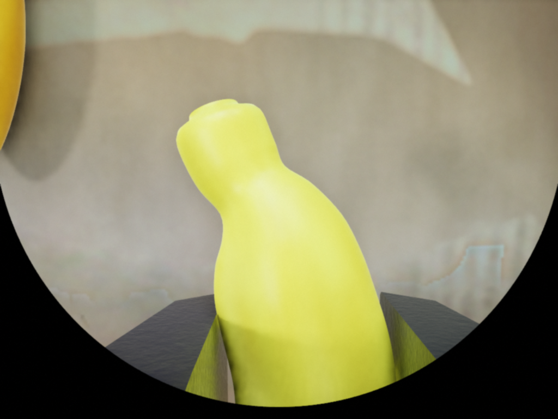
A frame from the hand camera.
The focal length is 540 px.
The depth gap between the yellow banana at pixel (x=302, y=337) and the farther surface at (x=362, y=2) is 0.06 metres.
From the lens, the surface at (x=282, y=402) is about 0.06 metres away.
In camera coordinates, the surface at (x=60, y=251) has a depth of 0.13 metres.
